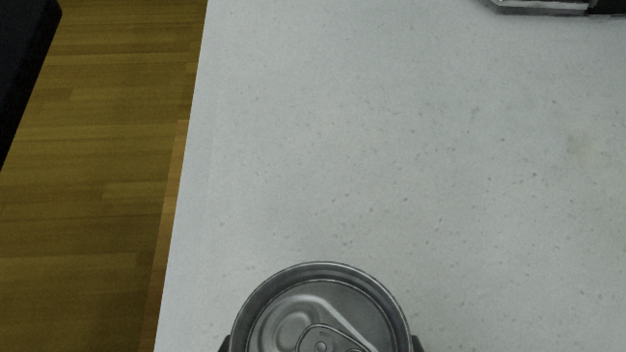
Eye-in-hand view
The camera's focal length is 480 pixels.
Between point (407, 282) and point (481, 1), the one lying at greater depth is point (481, 1).
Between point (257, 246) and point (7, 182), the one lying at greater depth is point (7, 182).
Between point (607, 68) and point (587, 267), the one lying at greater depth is point (607, 68).
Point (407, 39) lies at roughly 424 millimeters from the camera.
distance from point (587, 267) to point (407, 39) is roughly 240 millimeters
